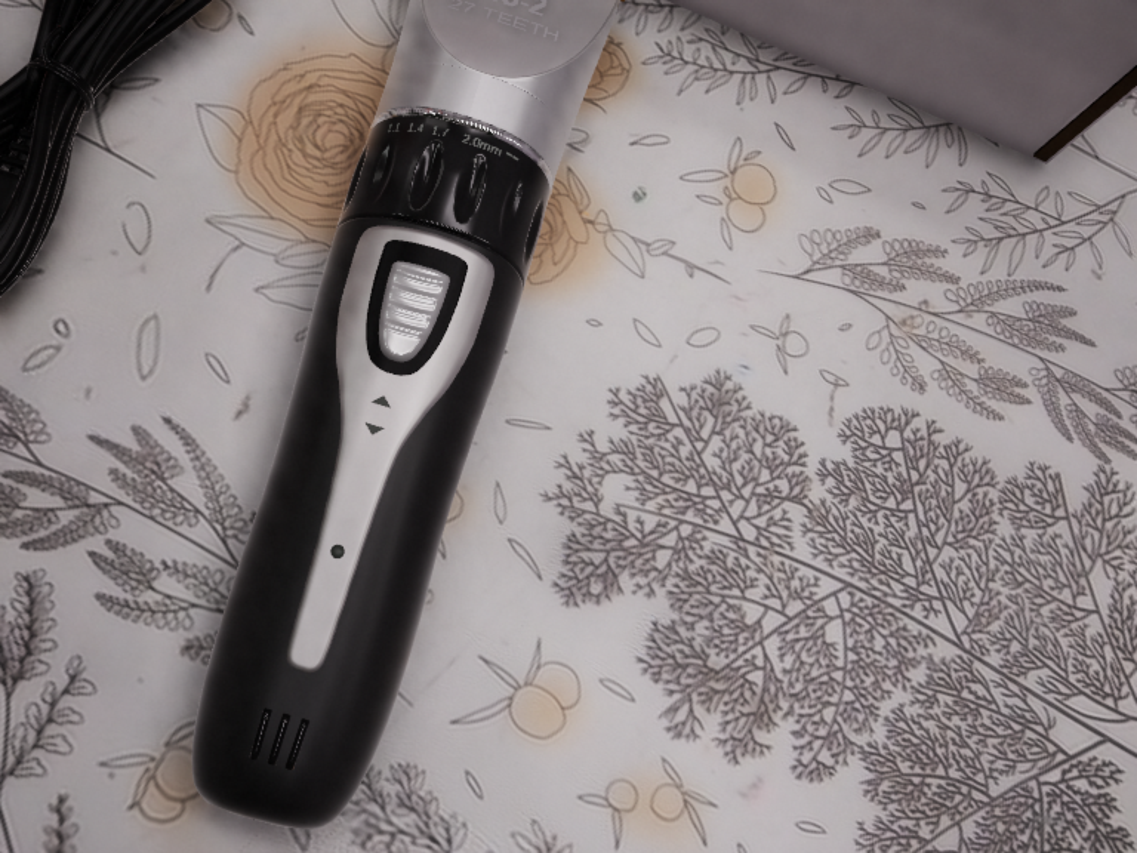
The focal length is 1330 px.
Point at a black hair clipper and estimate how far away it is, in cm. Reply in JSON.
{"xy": [401, 251], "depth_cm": 22.5}
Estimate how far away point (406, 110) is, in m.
0.237
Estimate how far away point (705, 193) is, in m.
0.285
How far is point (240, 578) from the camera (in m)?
0.220
